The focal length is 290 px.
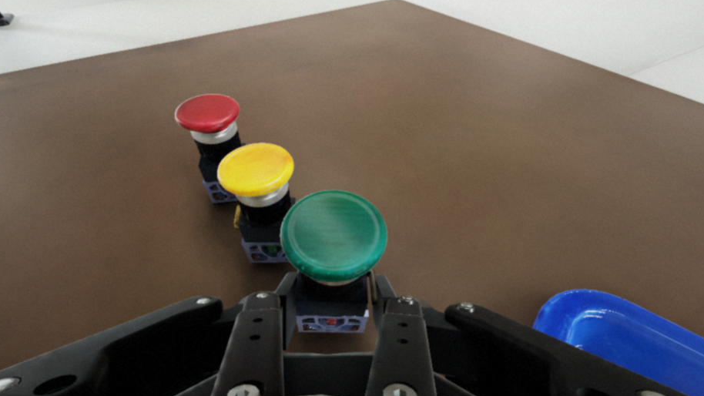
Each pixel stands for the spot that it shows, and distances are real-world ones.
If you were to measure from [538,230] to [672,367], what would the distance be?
0.096 meters

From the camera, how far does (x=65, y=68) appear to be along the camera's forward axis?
1.270 ft

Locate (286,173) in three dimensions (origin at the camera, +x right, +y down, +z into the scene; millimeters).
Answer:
(-33, -12, 142)

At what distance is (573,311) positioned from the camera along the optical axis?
0.154 meters

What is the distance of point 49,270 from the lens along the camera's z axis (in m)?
0.184

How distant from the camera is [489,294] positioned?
18.6cm

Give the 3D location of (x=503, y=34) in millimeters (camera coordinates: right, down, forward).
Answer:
(252, -275, 508)

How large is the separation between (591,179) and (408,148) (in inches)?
6.22

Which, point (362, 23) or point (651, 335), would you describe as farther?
point (362, 23)

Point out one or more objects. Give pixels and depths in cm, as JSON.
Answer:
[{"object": "yellow button", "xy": [257, 166], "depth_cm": 14.5}, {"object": "green button", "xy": [329, 230], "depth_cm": 10.4}]

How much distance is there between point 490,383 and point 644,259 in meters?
0.194

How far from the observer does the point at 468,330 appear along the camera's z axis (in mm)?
90

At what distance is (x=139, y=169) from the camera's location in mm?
253

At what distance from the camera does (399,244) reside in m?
0.209

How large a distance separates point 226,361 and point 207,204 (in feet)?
0.652

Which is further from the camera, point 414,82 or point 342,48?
point 342,48

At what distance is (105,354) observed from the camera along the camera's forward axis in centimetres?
6.3

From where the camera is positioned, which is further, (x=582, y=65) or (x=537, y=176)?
(x=582, y=65)
